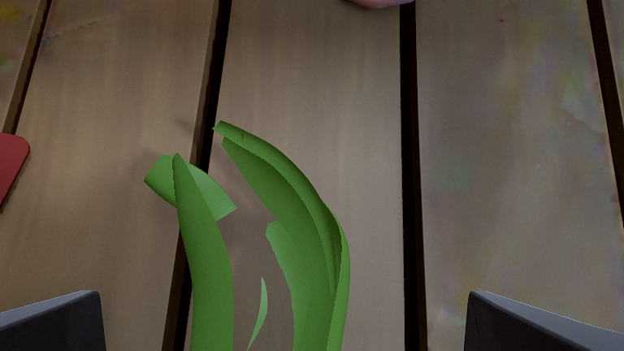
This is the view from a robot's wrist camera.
- measured depth of the spot at (x=15, y=266): 16.3cm
- distance camera to the spot at (x=176, y=333): 50.9cm
- sensor-to-spot at (x=332, y=14) distance: 19.6cm
